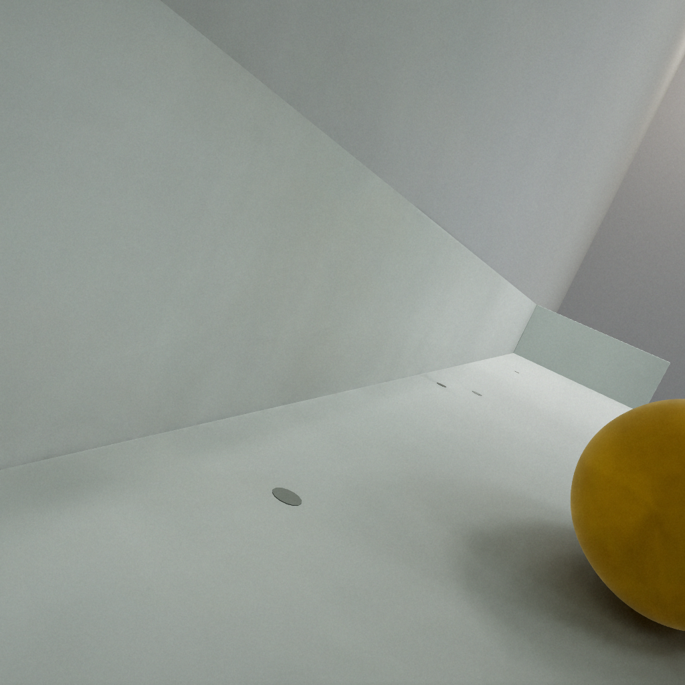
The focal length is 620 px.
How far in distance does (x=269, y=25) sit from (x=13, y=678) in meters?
0.21

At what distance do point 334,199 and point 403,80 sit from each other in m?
0.20

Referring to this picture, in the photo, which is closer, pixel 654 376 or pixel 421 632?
pixel 421 632

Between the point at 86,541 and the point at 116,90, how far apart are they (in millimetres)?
68

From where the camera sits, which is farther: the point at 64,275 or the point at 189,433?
the point at 189,433

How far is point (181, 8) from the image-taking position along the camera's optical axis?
18.2 centimetres

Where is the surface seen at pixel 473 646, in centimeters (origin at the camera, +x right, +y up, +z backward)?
(2.4, -5.5, -11.4)

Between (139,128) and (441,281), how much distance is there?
0.24 m

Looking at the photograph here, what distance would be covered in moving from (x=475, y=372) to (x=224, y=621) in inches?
16.96

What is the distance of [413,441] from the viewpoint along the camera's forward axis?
22.9 centimetres

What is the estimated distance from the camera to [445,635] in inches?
4.45

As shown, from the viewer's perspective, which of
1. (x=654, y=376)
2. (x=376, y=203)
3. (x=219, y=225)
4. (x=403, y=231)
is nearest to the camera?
(x=219, y=225)

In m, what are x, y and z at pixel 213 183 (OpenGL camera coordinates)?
(-0.025, 0.031, -0.121)

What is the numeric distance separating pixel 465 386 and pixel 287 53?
0.804ft

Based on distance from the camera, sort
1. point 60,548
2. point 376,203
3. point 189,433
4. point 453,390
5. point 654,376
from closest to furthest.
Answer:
1. point 60,548
2. point 189,433
3. point 376,203
4. point 453,390
5. point 654,376

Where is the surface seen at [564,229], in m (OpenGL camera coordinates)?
(0.527, 0.268, -1.482)

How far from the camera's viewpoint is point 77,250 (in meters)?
0.10

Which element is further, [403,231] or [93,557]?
[403,231]

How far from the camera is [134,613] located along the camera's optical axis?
8.5cm

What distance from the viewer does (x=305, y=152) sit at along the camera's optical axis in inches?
5.76

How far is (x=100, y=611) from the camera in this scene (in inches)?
3.27

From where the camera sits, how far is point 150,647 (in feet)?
0.27

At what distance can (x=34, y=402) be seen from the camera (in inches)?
4.16
